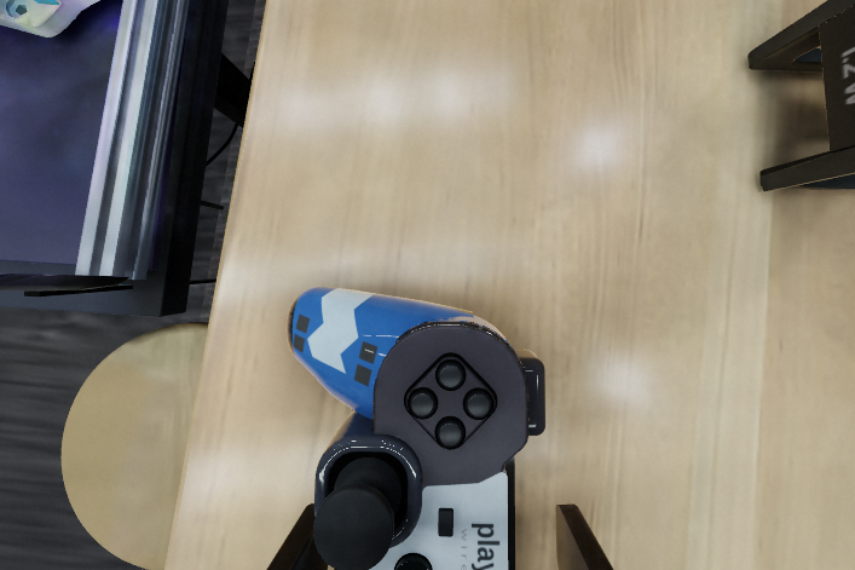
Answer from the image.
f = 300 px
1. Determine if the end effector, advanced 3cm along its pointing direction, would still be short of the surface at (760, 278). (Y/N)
N
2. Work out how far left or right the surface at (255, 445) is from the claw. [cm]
7.8cm left
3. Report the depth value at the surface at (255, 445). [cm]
12.6cm
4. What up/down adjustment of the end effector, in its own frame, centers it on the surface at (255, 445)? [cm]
1.5cm up
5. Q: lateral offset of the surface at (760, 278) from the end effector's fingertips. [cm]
13.6cm right
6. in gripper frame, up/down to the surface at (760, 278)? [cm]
8.4cm up
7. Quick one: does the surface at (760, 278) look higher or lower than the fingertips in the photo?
higher
